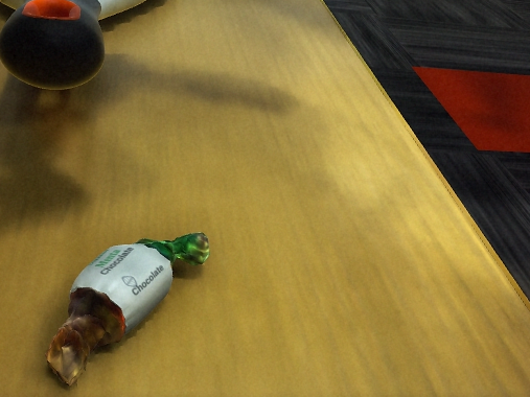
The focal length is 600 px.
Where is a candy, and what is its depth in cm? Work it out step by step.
Location: (108, 279)
Endpoints: (46, 357), (170, 241)
Size in the image = sqrt((170 - 46)**2 + (357 - 241)**2) = 170 px
Physical size ~ 4.5 cm
Depth = focal length * physical size / size in the image = 600 * 4.5 / 170 = 15.9 cm
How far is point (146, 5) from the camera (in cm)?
36.3
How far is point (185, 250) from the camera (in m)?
0.168
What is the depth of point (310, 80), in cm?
31.1
